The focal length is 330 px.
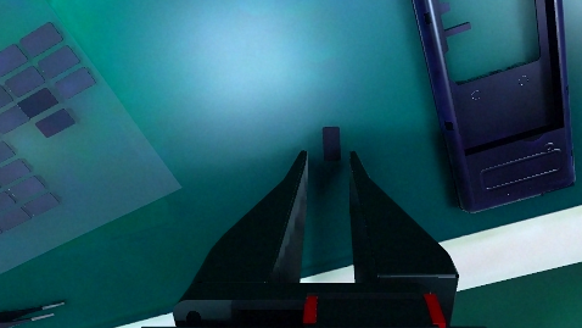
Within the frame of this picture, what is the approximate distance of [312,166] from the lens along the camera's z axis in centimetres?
16.7

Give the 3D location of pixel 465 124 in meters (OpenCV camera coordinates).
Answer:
(0.082, -0.018, 0.141)

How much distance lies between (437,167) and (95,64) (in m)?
0.17

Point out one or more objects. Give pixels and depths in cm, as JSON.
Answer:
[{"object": "black plastic housing", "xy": [513, 149], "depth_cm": 13.7}]

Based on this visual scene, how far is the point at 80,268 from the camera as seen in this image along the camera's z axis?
0.22 m

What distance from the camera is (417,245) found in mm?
89

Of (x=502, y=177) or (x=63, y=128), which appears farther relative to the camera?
(x=63, y=128)

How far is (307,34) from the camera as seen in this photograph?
0.14 meters

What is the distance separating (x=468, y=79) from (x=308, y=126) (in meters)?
0.08

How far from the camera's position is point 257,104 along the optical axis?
0.16 metres

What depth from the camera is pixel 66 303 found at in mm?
231

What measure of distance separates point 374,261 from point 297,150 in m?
0.09

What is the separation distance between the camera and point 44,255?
21.4cm

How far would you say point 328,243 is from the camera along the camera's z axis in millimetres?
187

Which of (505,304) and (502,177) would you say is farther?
(505,304)

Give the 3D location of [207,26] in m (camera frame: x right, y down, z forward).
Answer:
(-0.034, -0.060, 0.143)

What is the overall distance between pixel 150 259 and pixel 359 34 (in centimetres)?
17.1

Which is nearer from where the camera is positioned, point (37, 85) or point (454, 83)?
point (454, 83)
